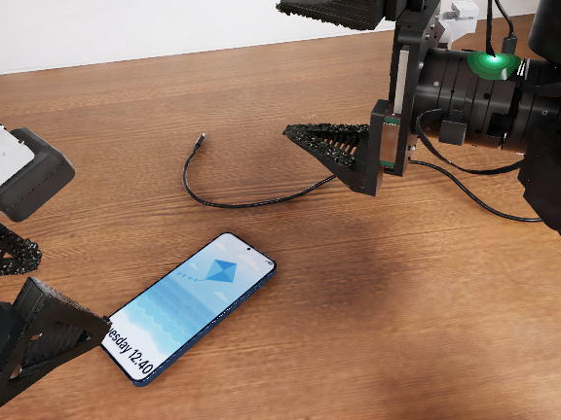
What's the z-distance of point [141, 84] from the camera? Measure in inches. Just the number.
28.8
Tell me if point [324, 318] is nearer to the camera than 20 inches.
Yes
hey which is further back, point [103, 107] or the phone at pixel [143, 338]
point [103, 107]
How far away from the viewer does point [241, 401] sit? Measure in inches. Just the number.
13.8
